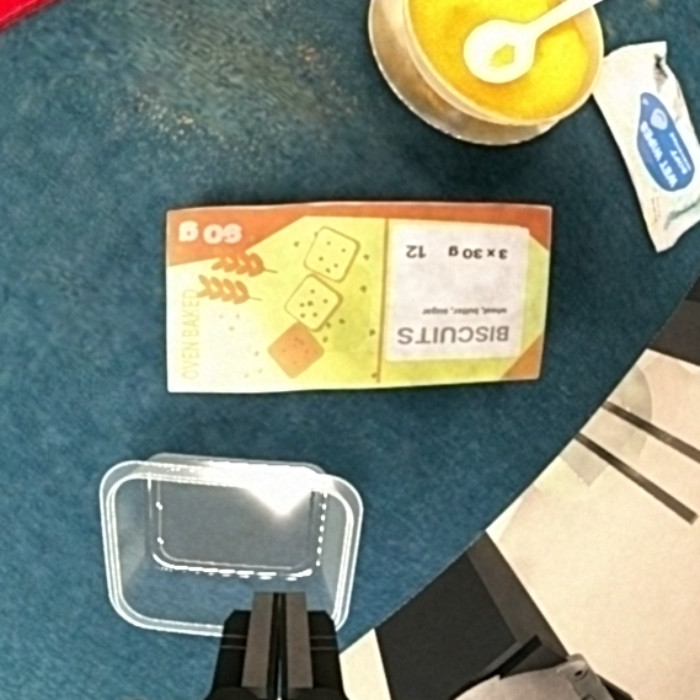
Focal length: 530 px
### So which is further, the off-white bowl at [591, 28] or the clear plastic container at [181, 557]? Answer in a sentence.
The clear plastic container lies farther out.

### So which is further, the surface at [449, 650] or the surface at [680, 193]? Answer in a sentence.
The surface at [449, 650] lies farther out.

### So which is further, the surface at [535, 115] or the surface at [672, 102]? Answer in a sentence.
The surface at [672, 102] lies farther out.

### So which is further, the white spoon at [479, 62] or the surface at [507, 616]? Answer in a sentence.
The surface at [507, 616] lies farther out.

